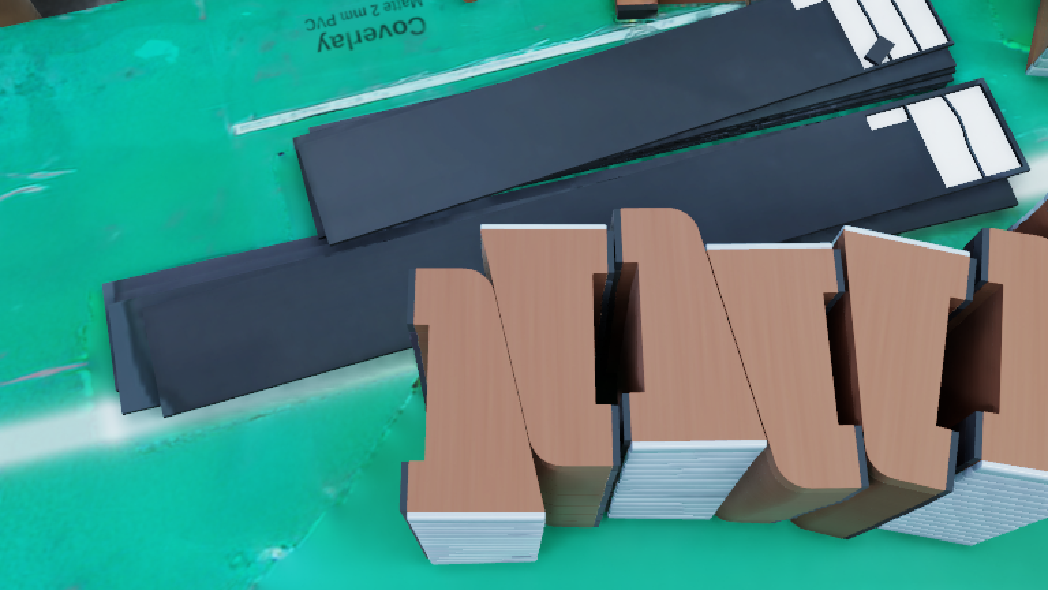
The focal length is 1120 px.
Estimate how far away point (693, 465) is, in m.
0.702
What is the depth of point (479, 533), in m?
0.691
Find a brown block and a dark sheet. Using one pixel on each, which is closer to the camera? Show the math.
Brown block: at (777, 322), depth ≈ 68.4 cm
Dark sheet: at (812, 100), depth ≈ 97.9 cm
Compare the depths: 68.4 < 97.9
Answer: brown block
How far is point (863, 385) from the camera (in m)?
0.671
